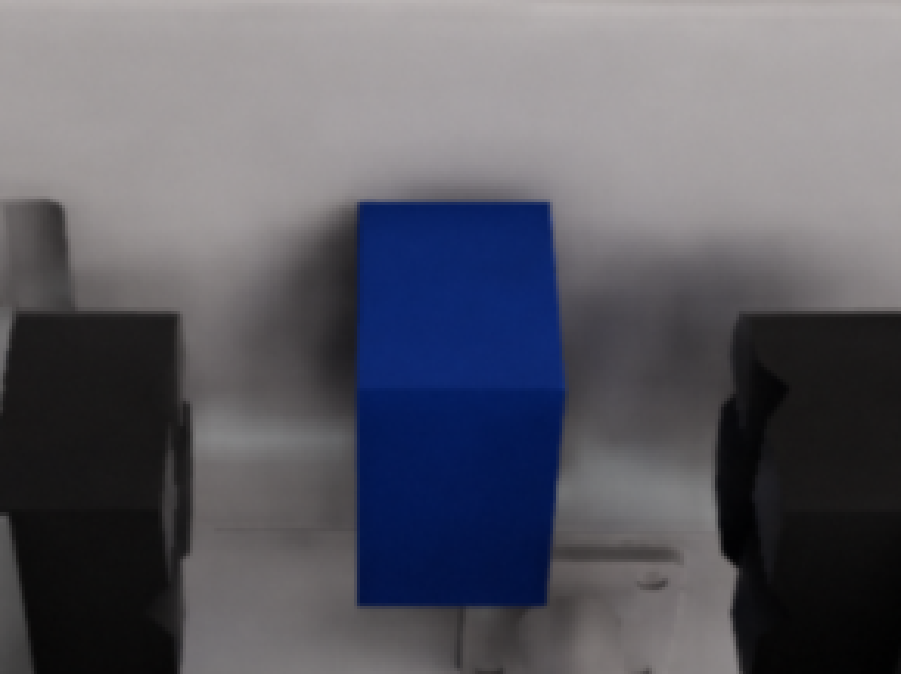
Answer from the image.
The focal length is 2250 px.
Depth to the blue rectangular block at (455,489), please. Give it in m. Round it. Its depth is about 0.14 m.
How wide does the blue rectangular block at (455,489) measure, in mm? Best guess: 12 mm.
